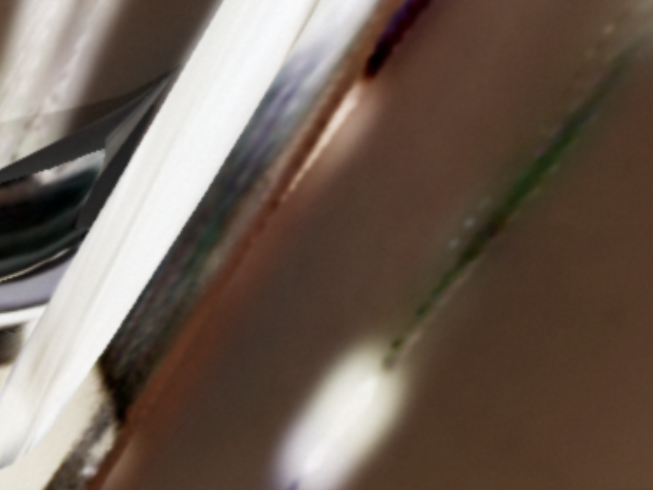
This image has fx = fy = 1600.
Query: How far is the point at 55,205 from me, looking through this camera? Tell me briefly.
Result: The distance from the camera to the point at 55,205 is 101.0 centimeters.
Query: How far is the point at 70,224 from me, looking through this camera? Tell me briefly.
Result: The distance from the camera to the point at 70,224 is 102.1 centimeters.
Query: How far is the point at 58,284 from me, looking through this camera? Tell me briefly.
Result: The distance from the camera to the point at 58,284 is 104.3 centimeters.
